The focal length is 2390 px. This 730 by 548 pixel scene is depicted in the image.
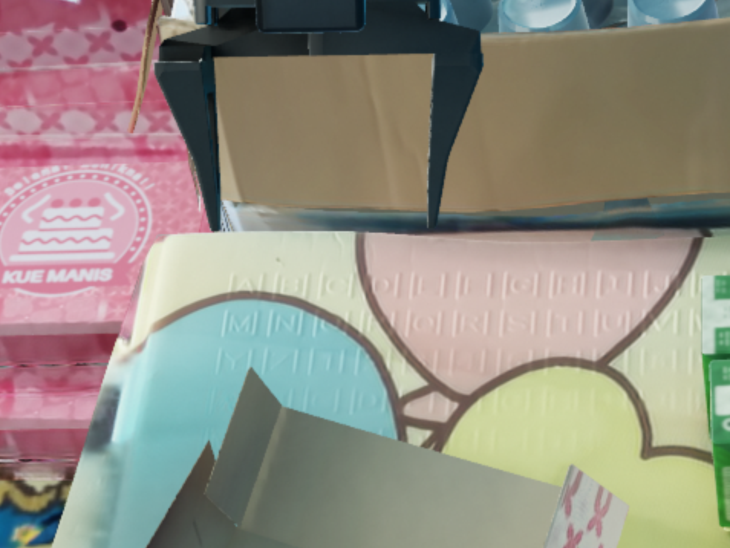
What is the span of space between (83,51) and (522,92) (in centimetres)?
45.4

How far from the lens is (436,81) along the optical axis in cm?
98.6

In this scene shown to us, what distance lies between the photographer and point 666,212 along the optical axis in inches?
51.34

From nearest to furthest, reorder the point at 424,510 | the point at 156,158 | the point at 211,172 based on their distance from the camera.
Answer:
the point at 211,172, the point at 424,510, the point at 156,158

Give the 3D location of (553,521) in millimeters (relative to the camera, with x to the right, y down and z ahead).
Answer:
(86, 113, 1094)

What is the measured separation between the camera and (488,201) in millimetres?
1270

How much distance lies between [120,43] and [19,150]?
0.13 m

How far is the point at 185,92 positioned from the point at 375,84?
0.839 feet

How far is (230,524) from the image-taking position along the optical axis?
1205 mm

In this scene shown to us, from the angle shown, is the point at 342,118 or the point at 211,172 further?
the point at 342,118

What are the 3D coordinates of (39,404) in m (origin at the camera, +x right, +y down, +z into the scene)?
(-0.217, 0.087, 1.583)

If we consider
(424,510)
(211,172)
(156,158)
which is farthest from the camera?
(156,158)

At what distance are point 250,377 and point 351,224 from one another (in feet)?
0.69

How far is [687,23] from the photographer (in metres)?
1.18

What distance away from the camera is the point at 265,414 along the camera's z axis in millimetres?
1201

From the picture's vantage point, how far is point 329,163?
1.28 m

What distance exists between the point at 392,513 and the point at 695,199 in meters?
0.25

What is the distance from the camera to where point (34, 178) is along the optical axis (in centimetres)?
162.3

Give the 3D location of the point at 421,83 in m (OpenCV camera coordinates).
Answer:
(0.029, -0.097, 1.221)

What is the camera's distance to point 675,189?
1.25 meters

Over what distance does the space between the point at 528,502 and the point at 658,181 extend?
192 millimetres

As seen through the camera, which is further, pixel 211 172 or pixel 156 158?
pixel 156 158
